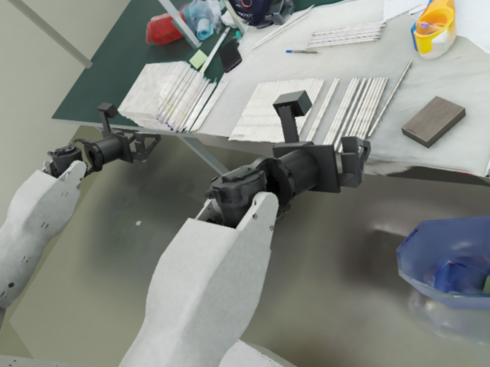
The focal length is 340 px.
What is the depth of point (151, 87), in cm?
125.5
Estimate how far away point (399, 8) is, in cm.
93.8
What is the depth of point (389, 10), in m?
0.955
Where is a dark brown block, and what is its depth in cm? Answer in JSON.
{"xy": [430, 130], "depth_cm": 70.0}
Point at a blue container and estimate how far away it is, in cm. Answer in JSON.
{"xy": [458, 265], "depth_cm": 118.8}
